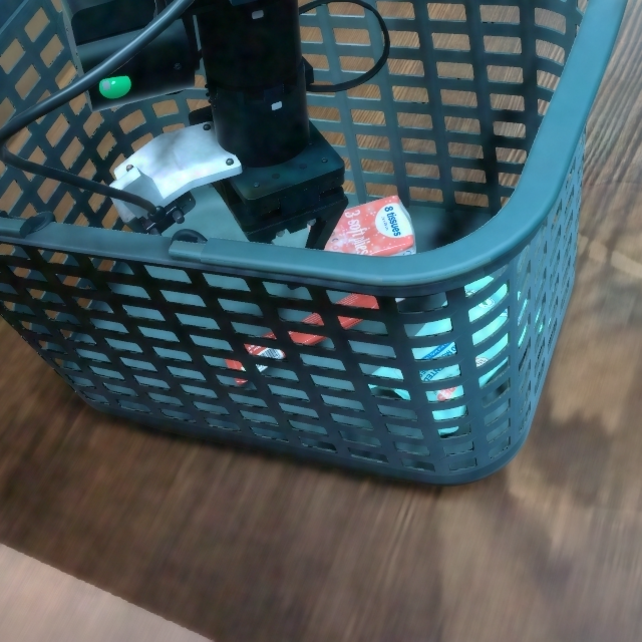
Is pixel x=612, y=103 further away from the camera than the grey plastic basket at x=136, y=358? Yes.
I want to know how far pixel x=175, y=36 is from the camera. It's roughly 58.0 cm from the lens.
distance camera pixel x=423, y=12 72.0 cm.
What depth does the camera see pixel x=262, y=64 at? About 60.5 cm from the camera.
